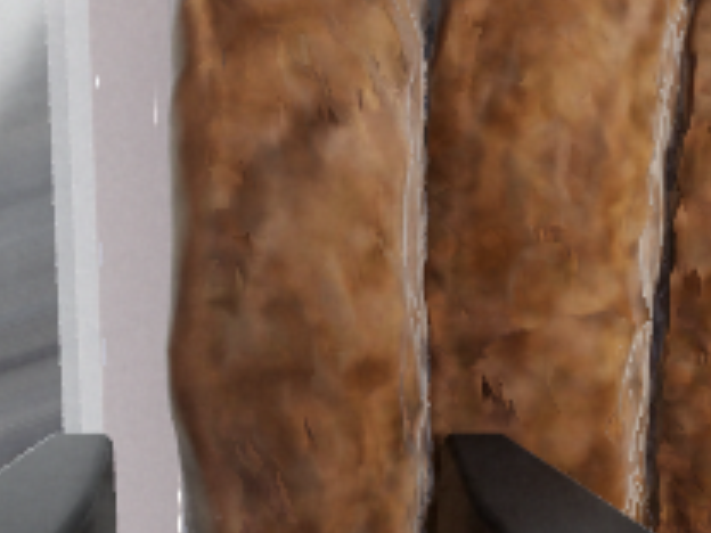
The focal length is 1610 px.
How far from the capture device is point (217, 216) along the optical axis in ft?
0.285

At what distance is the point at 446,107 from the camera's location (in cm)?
10.7

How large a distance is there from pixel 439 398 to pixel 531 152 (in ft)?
0.059

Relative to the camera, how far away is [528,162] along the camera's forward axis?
0.107m

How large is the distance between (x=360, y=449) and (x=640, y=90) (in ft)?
0.115

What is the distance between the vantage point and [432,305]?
4.28 inches

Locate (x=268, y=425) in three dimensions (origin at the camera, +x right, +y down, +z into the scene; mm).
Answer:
(-5, 9, 88)

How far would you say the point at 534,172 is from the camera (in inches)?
4.22

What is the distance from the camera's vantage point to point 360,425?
8.9cm

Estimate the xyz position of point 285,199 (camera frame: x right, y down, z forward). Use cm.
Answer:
(-0.4, -0.4, 8.7)

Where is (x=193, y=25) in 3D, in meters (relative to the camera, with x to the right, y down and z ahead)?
(-0.009, -0.014, 0.091)

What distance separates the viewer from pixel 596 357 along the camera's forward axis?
4.26 inches

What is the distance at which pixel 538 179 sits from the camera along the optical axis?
0.351 ft

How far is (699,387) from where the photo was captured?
12.8cm

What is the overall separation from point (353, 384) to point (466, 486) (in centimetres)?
1.3
